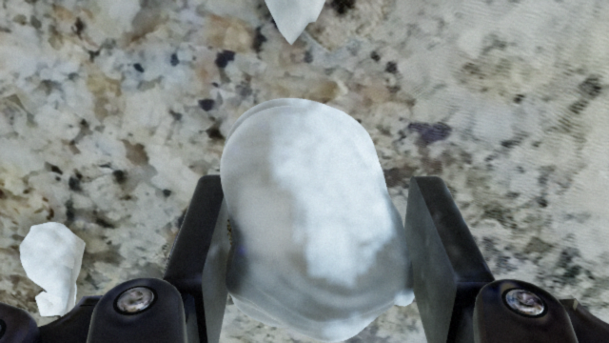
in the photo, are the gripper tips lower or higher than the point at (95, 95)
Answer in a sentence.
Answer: In the photo, the gripper tips appear lower than the point at (95, 95).
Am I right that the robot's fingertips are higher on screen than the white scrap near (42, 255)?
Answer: Yes.
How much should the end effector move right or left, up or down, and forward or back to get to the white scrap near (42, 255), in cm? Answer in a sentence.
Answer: The gripper-frame move from the fingertips to the white scrap near (42, 255) is 11.9 cm left, 6.9 cm down and 7.4 cm forward.
